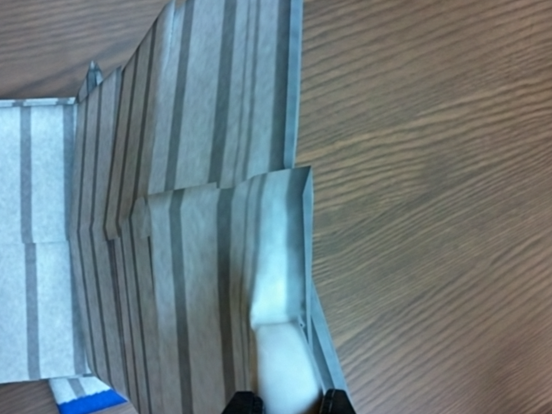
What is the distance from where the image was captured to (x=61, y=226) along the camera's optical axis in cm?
29.0

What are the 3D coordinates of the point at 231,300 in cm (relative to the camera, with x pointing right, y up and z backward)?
(-1.0, -2.2, -11.1)

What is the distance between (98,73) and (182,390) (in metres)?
0.222

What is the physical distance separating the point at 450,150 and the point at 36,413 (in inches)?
16.22

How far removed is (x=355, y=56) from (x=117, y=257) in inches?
11.70

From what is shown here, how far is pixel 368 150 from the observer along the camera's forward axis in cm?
43.1

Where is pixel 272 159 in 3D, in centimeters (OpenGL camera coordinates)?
(-0.1, 1.1, -11.2)

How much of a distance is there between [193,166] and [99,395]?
0.263 metres

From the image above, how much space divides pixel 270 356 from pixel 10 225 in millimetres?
257

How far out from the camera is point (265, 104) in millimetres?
120

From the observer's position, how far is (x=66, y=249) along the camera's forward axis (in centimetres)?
29.2

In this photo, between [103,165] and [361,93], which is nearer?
[103,165]

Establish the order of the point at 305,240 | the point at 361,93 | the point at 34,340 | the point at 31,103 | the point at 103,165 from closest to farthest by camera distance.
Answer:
1. the point at 305,240
2. the point at 103,165
3. the point at 34,340
4. the point at 31,103
5. the point at 361,93

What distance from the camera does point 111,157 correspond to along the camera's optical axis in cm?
23.3

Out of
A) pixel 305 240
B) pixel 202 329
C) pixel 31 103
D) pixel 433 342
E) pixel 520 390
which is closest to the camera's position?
pixel 305 240

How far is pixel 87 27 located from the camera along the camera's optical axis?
1.111ft

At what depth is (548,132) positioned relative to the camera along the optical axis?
52.1cm

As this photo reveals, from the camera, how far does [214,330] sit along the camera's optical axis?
0.123 m

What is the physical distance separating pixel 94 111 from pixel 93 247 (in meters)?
0.075

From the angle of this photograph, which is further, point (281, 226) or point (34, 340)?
point (34, 340)

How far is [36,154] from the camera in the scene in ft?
0.971

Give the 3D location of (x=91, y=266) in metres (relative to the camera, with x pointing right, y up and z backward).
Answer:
(-0.098, -0.031, -0.255)
